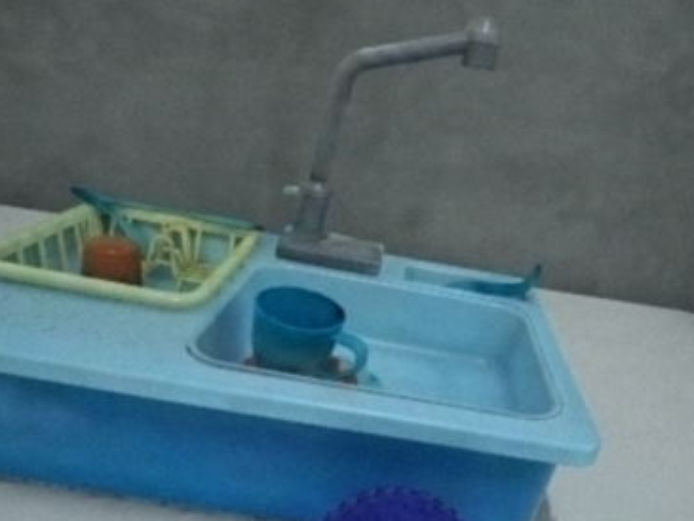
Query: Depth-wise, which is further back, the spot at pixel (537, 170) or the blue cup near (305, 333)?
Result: the spot at pixel (537, 170)
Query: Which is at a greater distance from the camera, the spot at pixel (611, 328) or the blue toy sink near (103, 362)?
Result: the spot at pixel (611, 328)
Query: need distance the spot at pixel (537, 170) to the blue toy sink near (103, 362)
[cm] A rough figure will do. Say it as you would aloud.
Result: sixty-three centimetres
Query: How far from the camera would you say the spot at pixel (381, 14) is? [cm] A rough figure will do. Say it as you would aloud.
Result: seventy-eight centimetres
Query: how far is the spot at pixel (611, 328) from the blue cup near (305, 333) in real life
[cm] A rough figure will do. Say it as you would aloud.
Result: fifty-two centimetres
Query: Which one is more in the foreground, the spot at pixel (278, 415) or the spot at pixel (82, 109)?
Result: the spot at pixel (278, 415)
